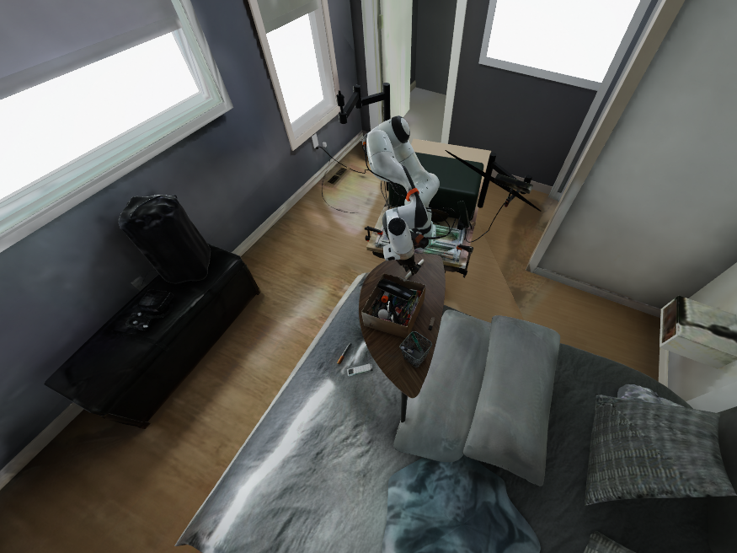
What's the overall length of the grey pillow at pixel column 495, row 437? Approximately 0.73 m.
What is the width of the grey pillow at pixel column 495, row 437? Approximately 0.33 m.
Please tell me the depth of the grey pillow at pixel column 495, row 437 as seen from the camera. Approximately 1.39 m.
